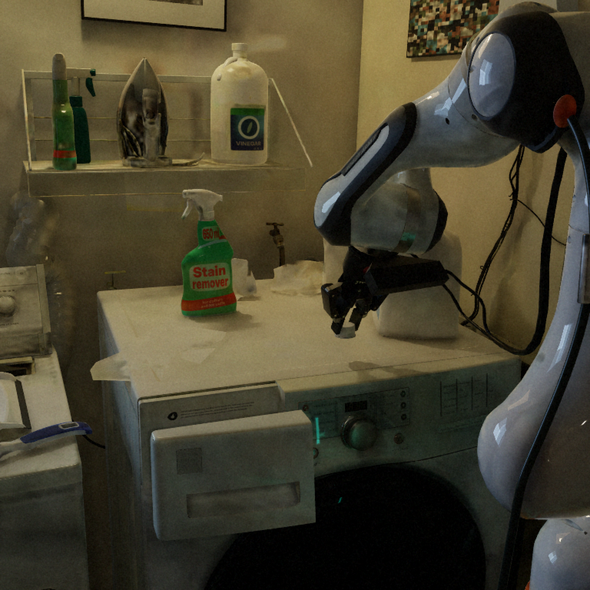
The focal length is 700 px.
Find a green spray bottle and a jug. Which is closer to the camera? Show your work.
Green spray bottle: at (212, 269), depth ≈ 145.2 cm
Jug: at (246, 105), depth ≈ 173.3 cm
Compare the depths: 145.2 < 173.3
Closer to the camera: green spray bottle
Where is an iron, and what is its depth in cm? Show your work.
Pixel: (144, 97)
Opposite edges: (117, 143), (168, 112)
Size in the image = √((168 - 117)² + (143 - 112)²) = 60 px
True size ≈ 14.5 cm
Depth = focal length × true size / size in the image = 700 × 14.5 / 60 = 169.2 cm
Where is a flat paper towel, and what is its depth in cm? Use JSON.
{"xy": [148, 346], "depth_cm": 128.4}
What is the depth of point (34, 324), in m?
1.471
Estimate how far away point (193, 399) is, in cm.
108.2
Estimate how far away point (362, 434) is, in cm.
112.3
